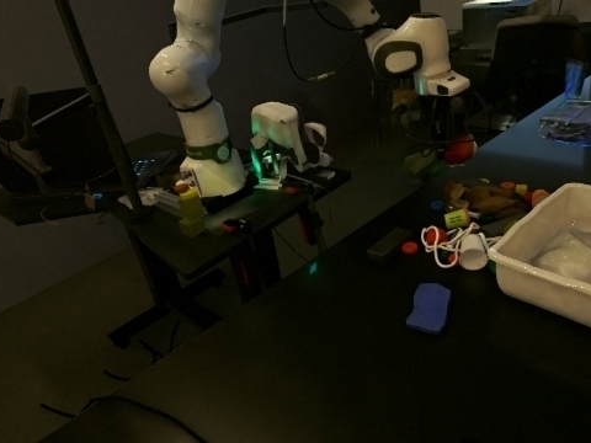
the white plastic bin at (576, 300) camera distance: 3 ft.
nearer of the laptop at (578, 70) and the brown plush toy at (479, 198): The brown plush toy.
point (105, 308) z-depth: 8 ft.
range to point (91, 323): 8 ft.
